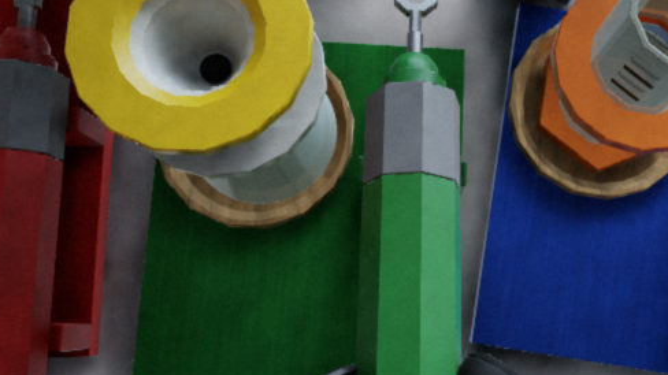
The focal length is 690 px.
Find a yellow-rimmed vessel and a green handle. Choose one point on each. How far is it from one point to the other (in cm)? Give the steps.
Yellow-rimmed vessel: pixel (171, 11), depth ≈ 12.2 cm
Green handle: pixel (426, 126), depth ≈ 13.8 cm
Offset in the image plane ≈ 4.8 cm
Depth offset = 13.8 - 12.2 = 1.6 cm
Total distance = √(offset in the image plane² + depth offset²) = √(4.8² + 1.6²) = 5.1 cm
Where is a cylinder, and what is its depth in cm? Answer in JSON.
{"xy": [638, 104], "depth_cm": 14.5}
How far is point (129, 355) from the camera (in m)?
0.173
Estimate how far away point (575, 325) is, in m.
0.175
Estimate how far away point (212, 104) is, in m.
0.114
